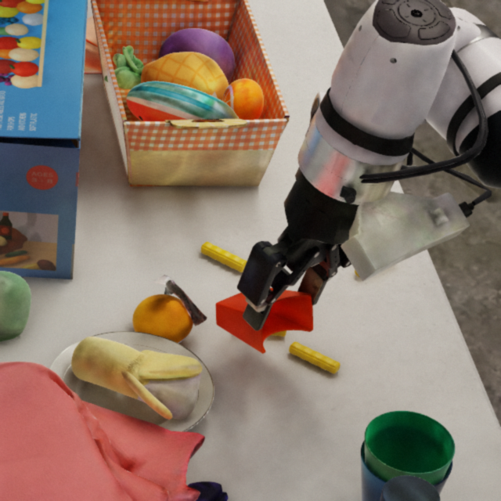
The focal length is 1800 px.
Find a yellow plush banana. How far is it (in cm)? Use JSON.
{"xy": [117, 362], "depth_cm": 163.8}
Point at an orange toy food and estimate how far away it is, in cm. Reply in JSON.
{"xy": [156, 315], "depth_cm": 172.9}
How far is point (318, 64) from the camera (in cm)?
221.3
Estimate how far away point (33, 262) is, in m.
1.806
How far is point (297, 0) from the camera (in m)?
2.338
